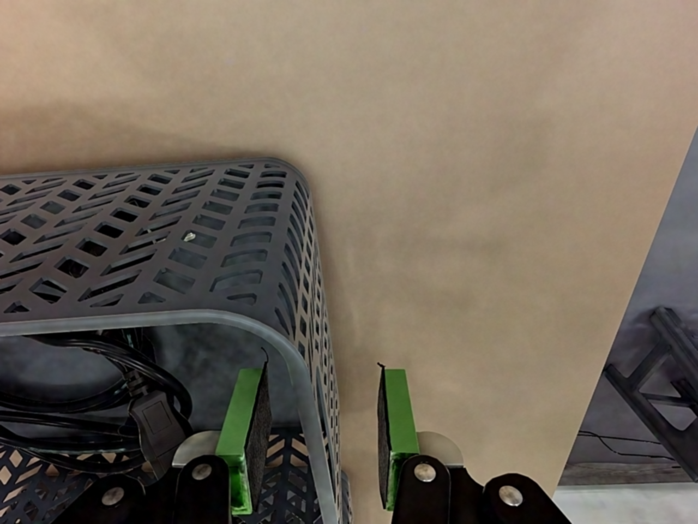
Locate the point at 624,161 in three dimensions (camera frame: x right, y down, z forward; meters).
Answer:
(0.137, -0.050, 0.215)

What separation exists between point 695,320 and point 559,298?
1.594 meters

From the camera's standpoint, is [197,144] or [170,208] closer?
[170,208]

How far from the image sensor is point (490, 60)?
190mm

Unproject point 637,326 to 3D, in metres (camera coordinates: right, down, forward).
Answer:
(0.981, 0.220, 1.475)

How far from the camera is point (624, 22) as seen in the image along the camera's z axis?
0.182m

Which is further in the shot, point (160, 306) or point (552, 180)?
point (552, 180)

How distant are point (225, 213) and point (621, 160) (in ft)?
0.657

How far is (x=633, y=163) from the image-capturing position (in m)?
0.216

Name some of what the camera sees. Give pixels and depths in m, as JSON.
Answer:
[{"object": "black coiled power cable", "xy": [122, 397], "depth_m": 0.288}]

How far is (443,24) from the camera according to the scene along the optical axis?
0.182 metres

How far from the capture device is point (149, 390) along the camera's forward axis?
8.65 inches

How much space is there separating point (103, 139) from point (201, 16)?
7.7 cm

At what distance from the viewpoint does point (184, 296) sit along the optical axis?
0.111m

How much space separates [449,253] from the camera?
245mm

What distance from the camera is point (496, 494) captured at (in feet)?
0.317

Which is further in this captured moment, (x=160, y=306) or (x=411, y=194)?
(x=411, y=194)

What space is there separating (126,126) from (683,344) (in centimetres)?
160.1
